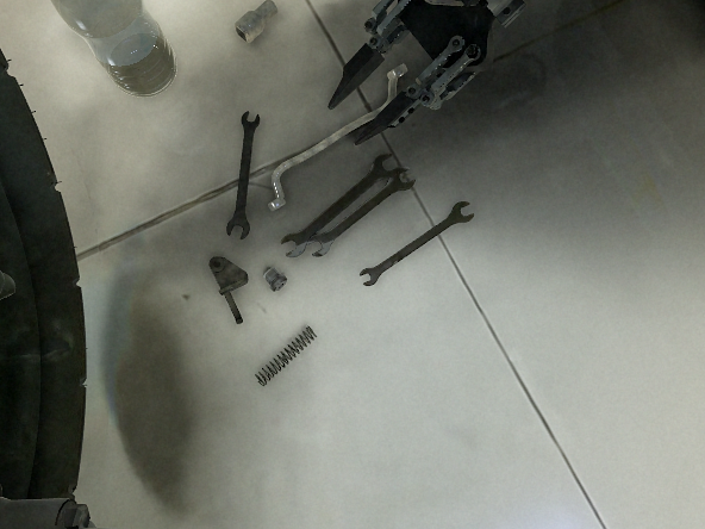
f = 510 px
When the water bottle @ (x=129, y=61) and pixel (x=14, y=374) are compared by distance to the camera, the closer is pixel (x=14, y=374).
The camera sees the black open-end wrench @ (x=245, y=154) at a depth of 45.6 centimeters.
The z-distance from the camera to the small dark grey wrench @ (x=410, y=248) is 44.2 centimeters.
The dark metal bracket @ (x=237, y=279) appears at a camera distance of 43.3 centimeters.
